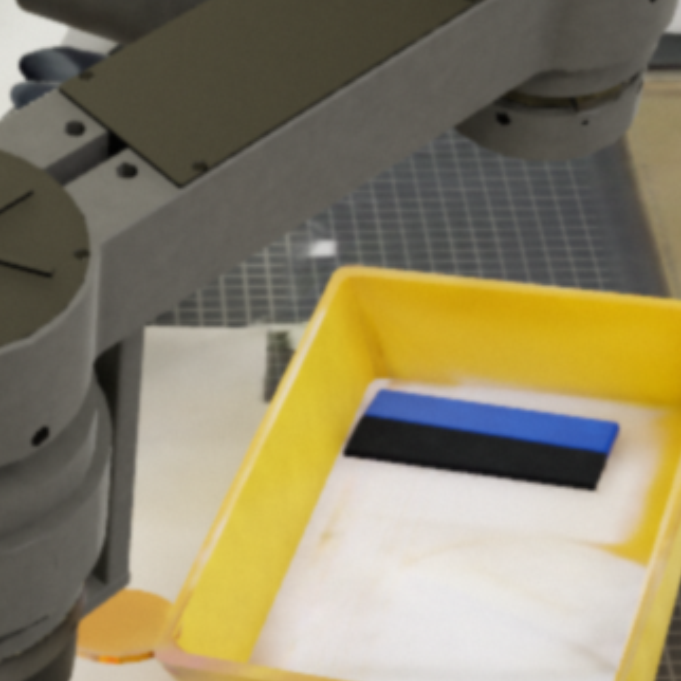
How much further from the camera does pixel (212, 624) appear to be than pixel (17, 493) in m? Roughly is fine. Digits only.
0.3
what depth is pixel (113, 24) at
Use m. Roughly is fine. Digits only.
1.3
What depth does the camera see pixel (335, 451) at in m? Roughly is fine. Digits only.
1.6
